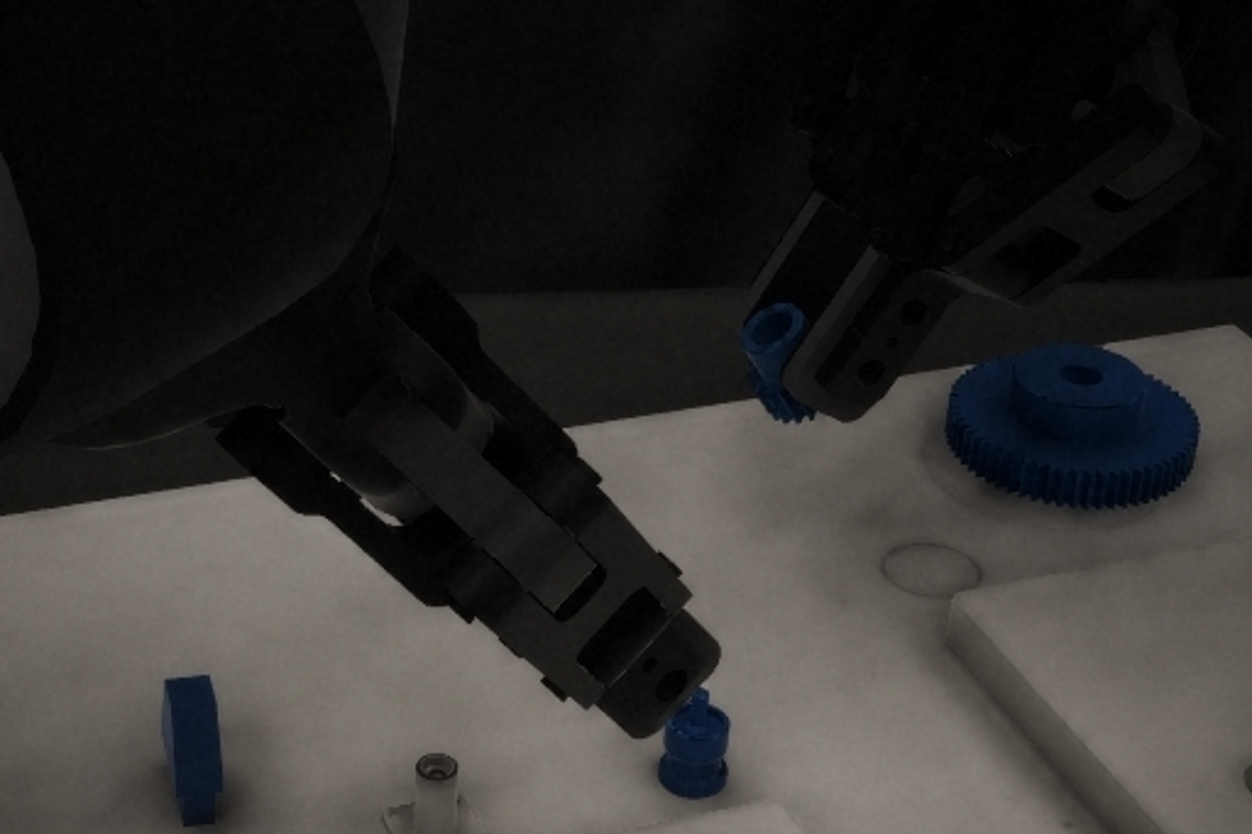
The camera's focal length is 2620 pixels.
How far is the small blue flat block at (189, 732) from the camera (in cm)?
51.7
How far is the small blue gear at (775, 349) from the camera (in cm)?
58.5
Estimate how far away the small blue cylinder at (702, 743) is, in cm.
52.4
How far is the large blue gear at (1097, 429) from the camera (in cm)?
64.0
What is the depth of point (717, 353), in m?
0.711
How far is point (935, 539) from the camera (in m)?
0.624
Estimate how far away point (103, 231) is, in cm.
16.5
